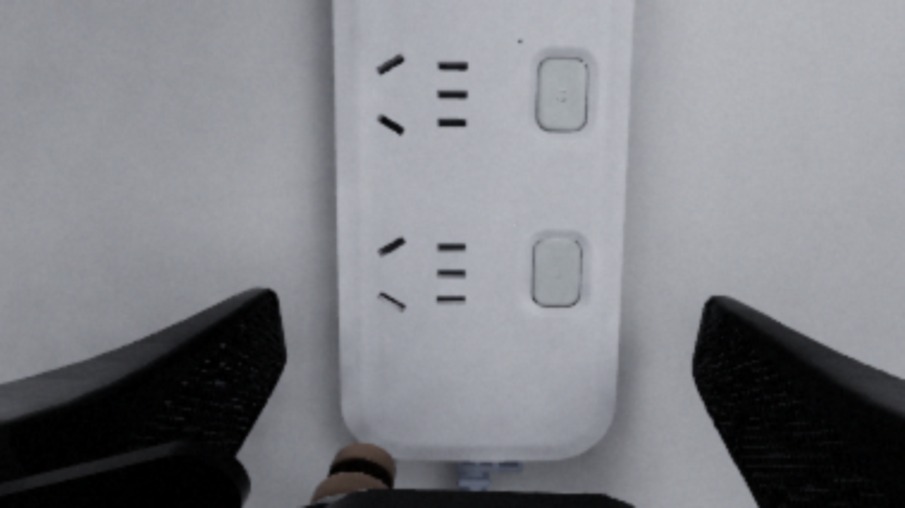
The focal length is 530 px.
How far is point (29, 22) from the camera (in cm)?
14.5
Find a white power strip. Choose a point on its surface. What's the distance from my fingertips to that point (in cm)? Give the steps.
Where the fingertips would meet: pixel (489, 327), depth ≈ 12.6 cm
White power strip: pixel (466, 201), depth ≈ 12.4 cm
Ahead = object depth - fingertip depth = 12.4 - 12.6 = -0.2 cm
Right of the fingertips ≈ -0.5 cm
Down from the fingertips ≈ -3.0 cm
Distance = √(ahead² + right² + down²) = √((-0.2)² + (-0.5)² + (-3.0)²) = 3.0 cm
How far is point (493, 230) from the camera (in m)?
0.125
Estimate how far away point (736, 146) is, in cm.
15.2
